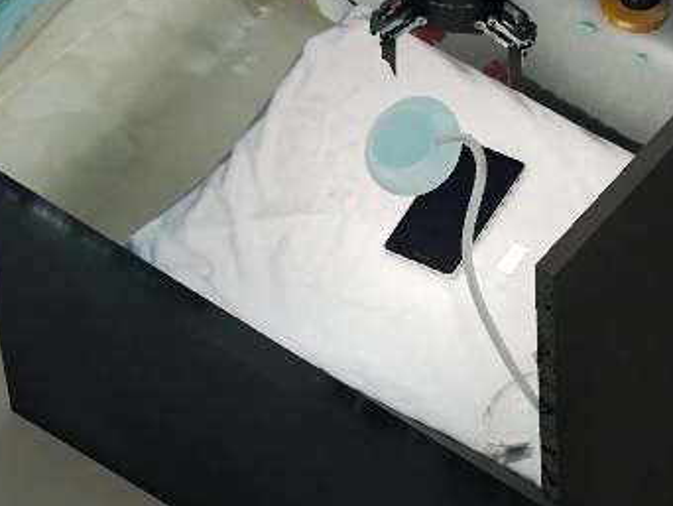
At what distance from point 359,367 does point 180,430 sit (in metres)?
0.203

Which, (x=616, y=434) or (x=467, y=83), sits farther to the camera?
(x=467, y=83)

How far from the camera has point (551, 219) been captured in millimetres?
4493

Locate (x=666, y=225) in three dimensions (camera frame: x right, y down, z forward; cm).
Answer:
(25.7, -2.2, 372.0)

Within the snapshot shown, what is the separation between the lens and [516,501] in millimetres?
4210

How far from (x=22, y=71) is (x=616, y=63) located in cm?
73.4

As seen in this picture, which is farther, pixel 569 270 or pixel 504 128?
pixel 504 128

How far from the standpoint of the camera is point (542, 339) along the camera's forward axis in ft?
12.059

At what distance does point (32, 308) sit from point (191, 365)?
0.208 m

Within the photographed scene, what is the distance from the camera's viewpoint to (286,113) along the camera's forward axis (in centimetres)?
458.6

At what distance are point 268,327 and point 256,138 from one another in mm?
224

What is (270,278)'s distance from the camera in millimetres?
4469

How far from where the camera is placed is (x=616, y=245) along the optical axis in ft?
11.995

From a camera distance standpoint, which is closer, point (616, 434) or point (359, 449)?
point (616, 434)

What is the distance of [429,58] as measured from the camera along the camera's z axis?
461.9 cm

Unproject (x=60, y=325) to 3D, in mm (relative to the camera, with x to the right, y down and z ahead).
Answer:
(-262, 69, 4503)

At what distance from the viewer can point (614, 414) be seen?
3.830 meters
